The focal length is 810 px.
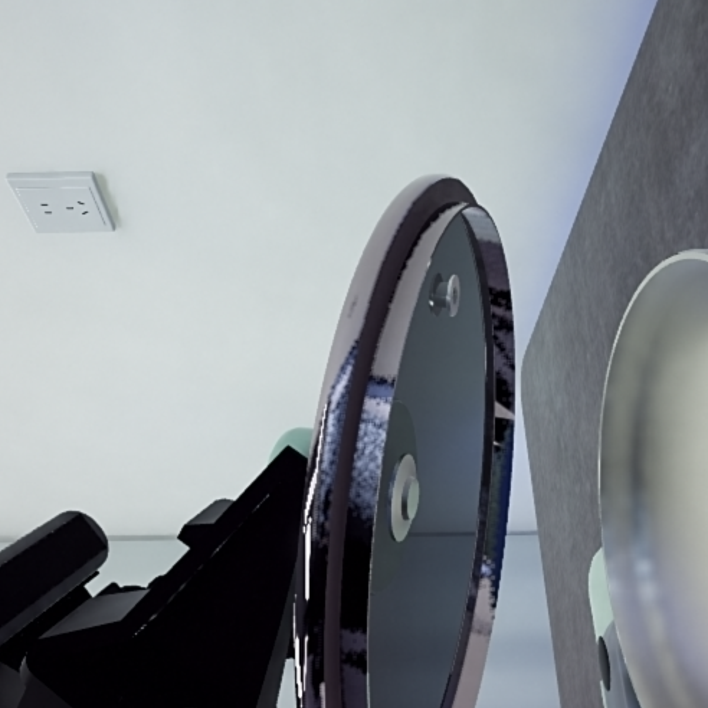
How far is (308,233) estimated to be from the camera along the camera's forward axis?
877 mm

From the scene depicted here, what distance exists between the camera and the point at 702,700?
10.82 inches

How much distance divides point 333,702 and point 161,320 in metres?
0.925

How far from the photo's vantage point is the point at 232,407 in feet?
4.089

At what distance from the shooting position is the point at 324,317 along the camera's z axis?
1.024 meters

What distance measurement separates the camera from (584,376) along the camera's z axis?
82.9 centimetres

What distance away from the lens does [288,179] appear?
0.802m

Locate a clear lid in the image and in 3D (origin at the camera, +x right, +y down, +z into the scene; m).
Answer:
(435,474), at (0.023, 0.035, 0.235)

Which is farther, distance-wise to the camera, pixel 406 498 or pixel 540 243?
pixel 540 243

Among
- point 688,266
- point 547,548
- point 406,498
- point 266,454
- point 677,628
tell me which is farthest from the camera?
point 266,454

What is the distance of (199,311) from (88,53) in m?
0.392

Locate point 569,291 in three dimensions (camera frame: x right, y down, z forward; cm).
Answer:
(23.1, -6.7, 88.4)

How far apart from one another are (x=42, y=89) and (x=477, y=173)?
40.3 cm

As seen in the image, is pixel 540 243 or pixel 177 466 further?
pixel 177 466

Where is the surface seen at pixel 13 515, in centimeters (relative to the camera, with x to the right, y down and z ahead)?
(-71.2, 33.9, 167.7)

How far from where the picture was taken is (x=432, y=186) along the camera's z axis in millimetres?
172

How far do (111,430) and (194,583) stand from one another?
3.818 feet

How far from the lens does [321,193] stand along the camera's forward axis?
2.694 feet
